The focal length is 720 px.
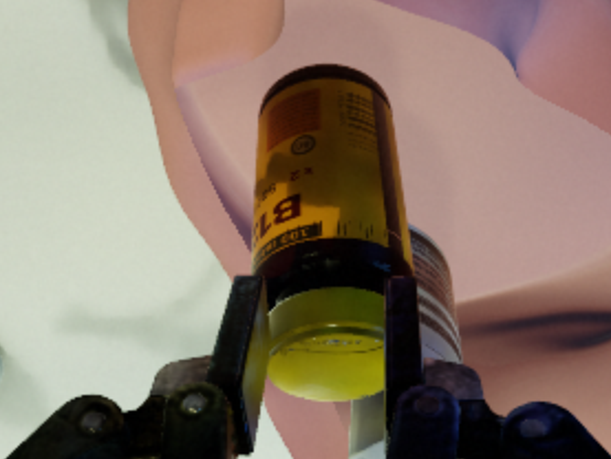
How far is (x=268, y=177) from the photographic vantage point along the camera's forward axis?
22.2 centimetres

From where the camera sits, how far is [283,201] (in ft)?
0.69

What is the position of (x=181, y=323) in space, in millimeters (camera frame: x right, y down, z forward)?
(-59, 45, 340)

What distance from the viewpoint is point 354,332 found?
18.3 centimetres

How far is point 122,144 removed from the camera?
290mm

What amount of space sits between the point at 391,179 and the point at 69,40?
141mm

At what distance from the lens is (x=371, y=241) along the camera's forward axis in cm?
19.7

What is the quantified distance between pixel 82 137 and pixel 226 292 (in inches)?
3.72

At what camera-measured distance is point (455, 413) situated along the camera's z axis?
4.86 inches

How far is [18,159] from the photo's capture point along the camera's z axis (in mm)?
299

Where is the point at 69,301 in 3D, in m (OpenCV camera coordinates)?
(-0.115, 0.036, 0.340)

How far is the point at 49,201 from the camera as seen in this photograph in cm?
30.9

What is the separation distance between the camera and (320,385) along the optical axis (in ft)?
0.65

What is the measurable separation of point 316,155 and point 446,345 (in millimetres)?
82

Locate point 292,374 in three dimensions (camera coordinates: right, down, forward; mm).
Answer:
(-4, 39, 193)

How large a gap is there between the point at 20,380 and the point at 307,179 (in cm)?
25.0
